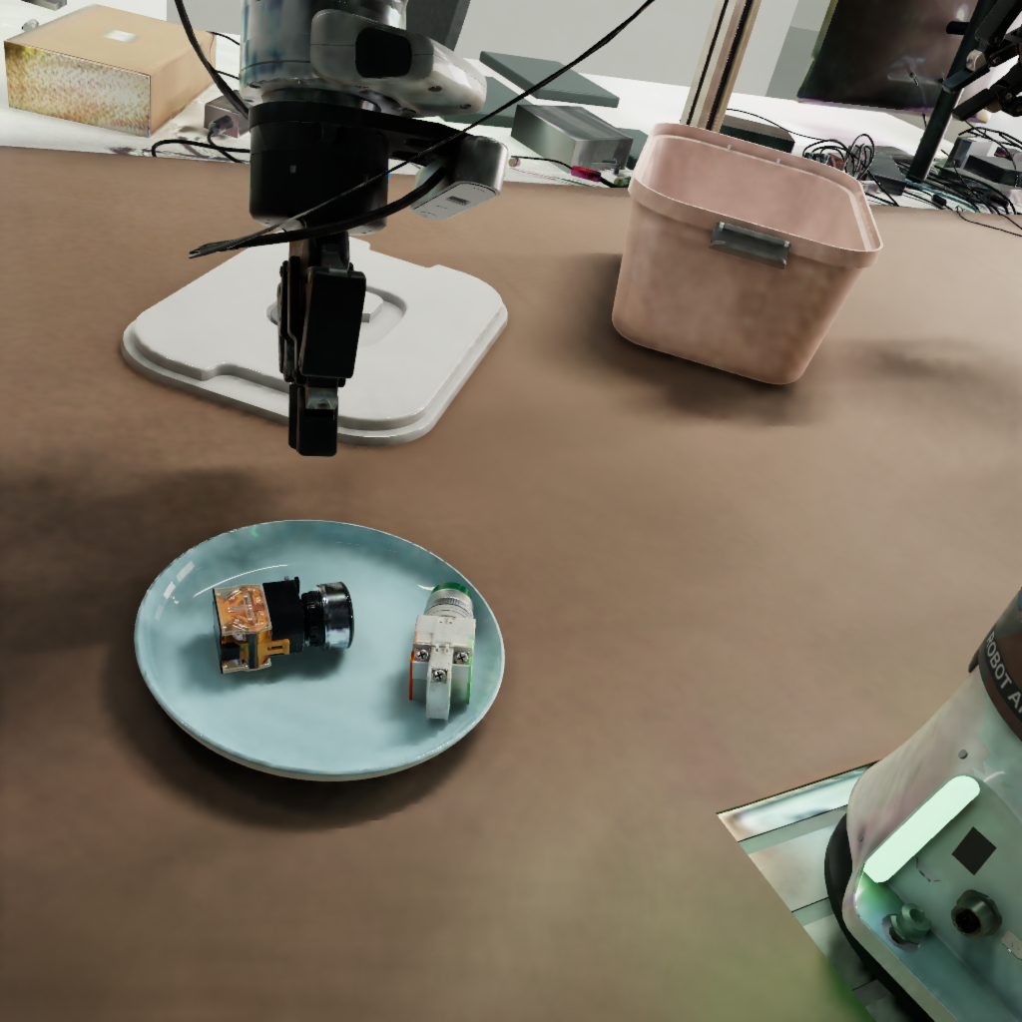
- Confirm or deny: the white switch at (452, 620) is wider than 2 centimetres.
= Yes.
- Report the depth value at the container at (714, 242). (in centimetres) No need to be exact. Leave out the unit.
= 81
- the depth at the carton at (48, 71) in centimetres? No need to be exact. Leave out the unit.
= 110
